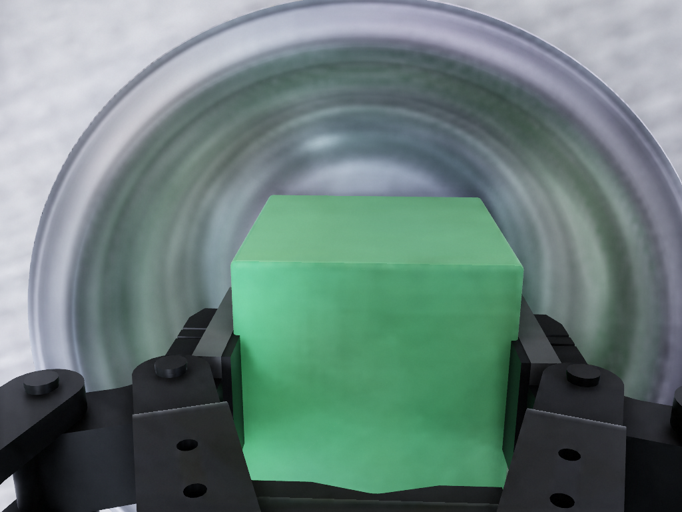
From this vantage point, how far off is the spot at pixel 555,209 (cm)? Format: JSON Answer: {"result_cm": 15.9}
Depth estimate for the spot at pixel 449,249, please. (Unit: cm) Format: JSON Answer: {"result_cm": 13.2}
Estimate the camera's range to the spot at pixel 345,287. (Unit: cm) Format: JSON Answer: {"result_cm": 12.5}
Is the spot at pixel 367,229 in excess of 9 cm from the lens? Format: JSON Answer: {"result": true}
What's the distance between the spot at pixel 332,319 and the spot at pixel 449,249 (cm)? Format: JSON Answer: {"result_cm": 2.5}
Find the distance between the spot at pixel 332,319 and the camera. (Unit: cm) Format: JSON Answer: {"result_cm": 12.7}
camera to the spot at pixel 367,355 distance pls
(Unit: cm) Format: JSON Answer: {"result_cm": 12.9}
